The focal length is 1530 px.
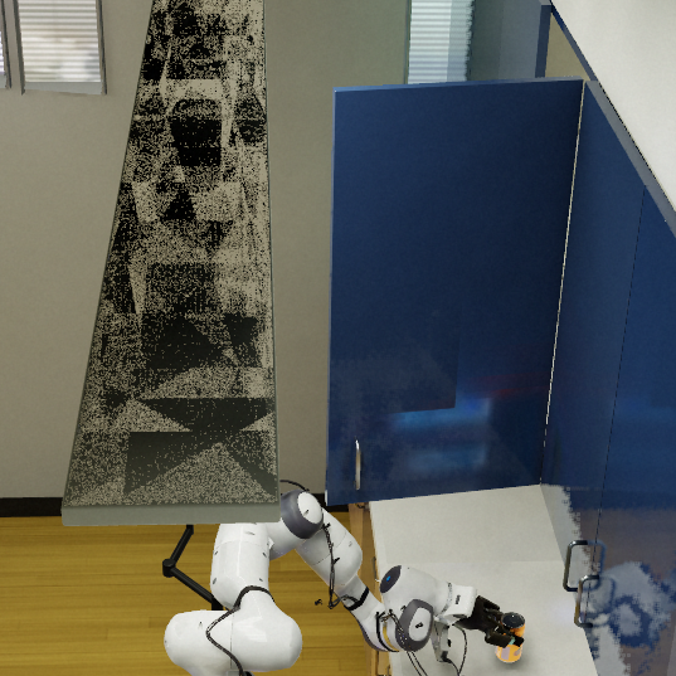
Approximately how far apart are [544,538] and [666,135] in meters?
1.81

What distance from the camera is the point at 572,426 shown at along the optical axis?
274.3 centimetres

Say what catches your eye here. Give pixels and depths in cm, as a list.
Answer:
- cupboard door [416, 393]: 288.2 cm

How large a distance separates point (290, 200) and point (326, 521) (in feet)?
6.22

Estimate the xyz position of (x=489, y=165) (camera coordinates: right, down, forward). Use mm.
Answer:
(263, -299, 2690)

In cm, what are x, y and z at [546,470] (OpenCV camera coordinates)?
(40.7, 25.7, 297.2)

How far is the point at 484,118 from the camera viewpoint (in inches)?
104.20

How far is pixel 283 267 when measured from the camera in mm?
4980

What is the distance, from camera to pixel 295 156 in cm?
480.3

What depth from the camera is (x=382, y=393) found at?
286.6 cm

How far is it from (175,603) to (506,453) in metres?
2.24

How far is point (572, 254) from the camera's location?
9.010 feet

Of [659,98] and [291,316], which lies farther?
[291,316]

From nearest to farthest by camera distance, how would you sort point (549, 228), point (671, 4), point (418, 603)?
1. point (671, 4)
2. point (549, 228)
3. point (418, 603)

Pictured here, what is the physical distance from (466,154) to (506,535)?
1460mm

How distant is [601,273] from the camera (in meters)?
2.52

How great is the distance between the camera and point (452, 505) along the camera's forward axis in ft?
13.05
